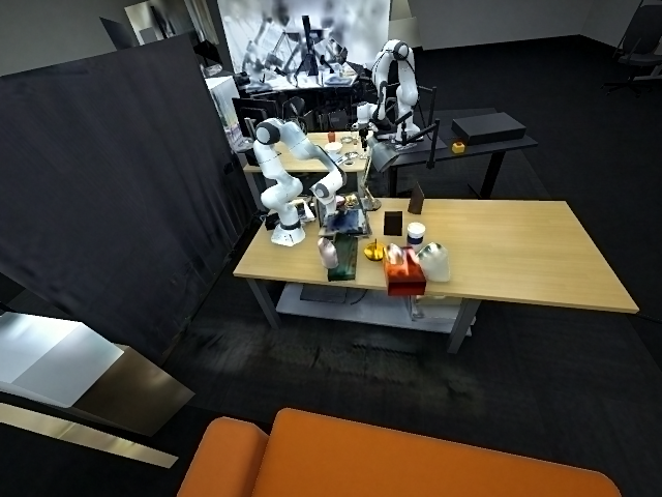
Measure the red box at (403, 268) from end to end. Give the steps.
Actual size ≈ 25.3 cm
Edge pixels: (400, 246), (408, 294)
Size in the image = √((408 − 400)² + (294 − 246)²) = 49 px
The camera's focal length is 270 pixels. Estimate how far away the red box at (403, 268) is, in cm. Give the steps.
Depth = focal length × actual size ÷ size in the image = 270 × 25.3 ÷ 49 = 139.4 cm
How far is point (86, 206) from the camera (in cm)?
140.5
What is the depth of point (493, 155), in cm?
248.9
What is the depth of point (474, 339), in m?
1.80
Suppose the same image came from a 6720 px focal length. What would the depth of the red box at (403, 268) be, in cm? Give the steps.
Depth = focal length × actual size ÷ size in the image = 6720 × 25.3 ÷ 49 = 3469.7 cm
